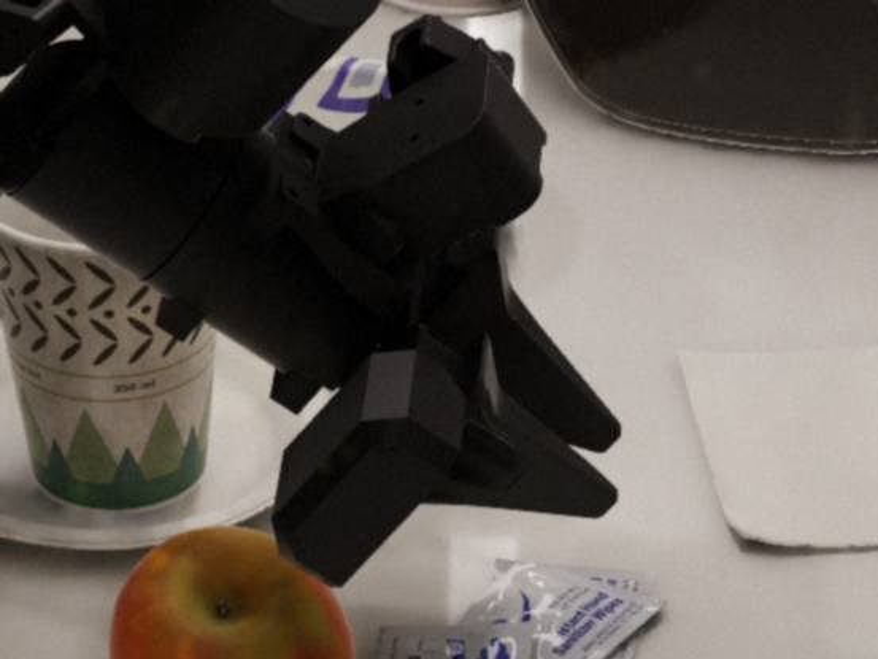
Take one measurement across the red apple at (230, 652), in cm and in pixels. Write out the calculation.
Real span: about 7.5 cm
Edge pixels: (107, 652), (354, 652)
Span in the image = 354 - 107 = 247 px
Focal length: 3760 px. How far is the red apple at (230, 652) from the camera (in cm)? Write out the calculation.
Depth = focal length * real span / span in the image = 3760 * 7.5 / 247 = 114.2 cm
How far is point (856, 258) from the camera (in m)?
1.420
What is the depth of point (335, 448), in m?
1.039
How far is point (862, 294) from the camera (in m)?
1.398
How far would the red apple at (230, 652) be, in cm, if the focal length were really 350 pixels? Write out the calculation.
Depth = focal length * real span / span in the image = 350 * 7.5 / 247 = 10.6 cm
